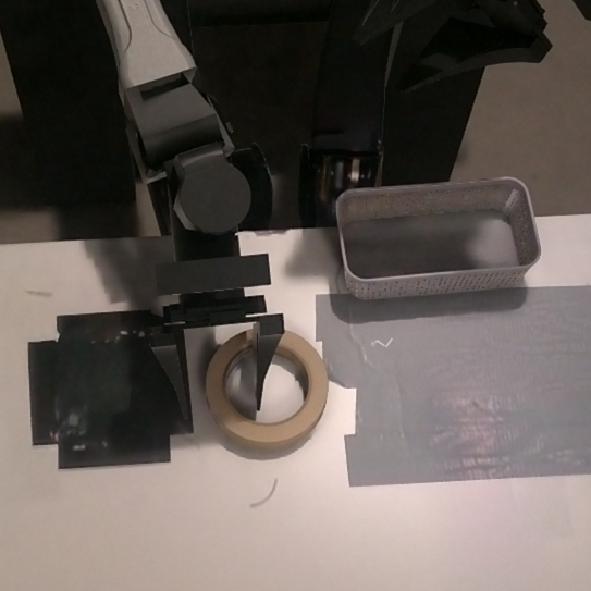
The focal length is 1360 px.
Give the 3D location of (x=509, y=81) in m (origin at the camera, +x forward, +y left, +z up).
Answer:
(2.277, -0.358, 0.358)

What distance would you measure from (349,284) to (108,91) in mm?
716

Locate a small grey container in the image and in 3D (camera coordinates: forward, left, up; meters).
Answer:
[406, 226], at (1.315, -0.107, 0.066)

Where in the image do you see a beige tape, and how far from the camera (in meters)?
(275, 441), 1.202 meters

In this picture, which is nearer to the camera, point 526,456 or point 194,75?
point 194,75

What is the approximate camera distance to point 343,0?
164.4cm

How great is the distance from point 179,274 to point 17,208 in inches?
44.59

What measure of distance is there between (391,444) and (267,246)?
22.6cm

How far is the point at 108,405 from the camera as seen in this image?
1.23 meters

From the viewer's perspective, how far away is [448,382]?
4.126 ft

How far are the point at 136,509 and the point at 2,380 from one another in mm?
174

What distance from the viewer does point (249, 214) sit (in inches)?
62.75

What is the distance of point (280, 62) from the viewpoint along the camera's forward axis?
2.27 m

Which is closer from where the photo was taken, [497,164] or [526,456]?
[526,456]

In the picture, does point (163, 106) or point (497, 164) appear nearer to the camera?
point (163, 106)

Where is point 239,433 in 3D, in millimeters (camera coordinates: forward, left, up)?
(1204, 49, -122)

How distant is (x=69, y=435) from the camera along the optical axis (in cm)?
122.1

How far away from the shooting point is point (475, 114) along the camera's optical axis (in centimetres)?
224.8

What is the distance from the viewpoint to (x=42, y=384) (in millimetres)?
1239
